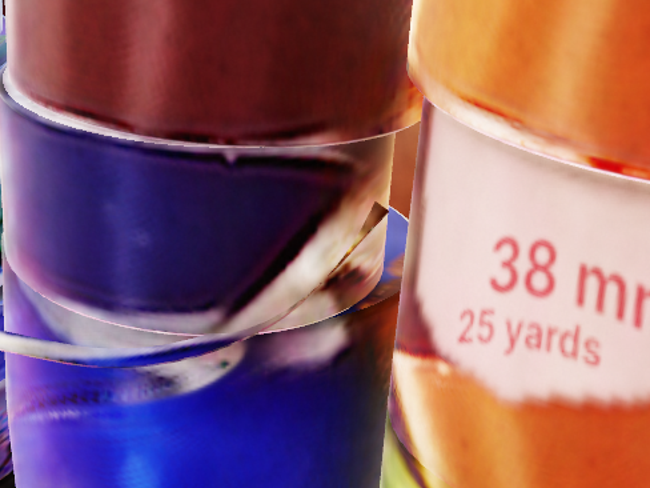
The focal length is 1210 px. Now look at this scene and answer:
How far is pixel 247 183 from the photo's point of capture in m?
0.17

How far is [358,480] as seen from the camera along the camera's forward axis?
213 mm

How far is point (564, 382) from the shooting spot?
15.3 centimetres

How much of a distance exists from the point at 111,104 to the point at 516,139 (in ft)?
0.20

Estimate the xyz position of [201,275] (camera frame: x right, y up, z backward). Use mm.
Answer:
(-18, -5, -176)

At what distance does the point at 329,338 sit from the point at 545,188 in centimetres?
5.8

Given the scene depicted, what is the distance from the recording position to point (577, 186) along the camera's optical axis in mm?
144

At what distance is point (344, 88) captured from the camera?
6.69 inches

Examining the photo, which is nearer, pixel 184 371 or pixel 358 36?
pixel 358 36

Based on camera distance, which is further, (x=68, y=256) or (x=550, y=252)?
(x=68, y=256)

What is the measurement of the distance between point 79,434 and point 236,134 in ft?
0.21

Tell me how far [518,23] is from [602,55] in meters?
0.01

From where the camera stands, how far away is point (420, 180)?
0.553 feet

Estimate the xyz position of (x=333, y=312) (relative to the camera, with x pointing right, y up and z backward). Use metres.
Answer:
(0.001, -0.011, -0.189)

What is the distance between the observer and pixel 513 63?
0.443 ft

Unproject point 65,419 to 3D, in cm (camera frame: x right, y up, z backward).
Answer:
(-4.2, -2.9, -20.1)

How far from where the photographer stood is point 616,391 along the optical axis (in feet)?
0.50

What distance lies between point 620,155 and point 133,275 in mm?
77

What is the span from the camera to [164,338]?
18.8 cm

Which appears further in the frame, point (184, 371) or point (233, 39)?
point (184, 371)

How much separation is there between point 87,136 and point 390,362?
0.223ft
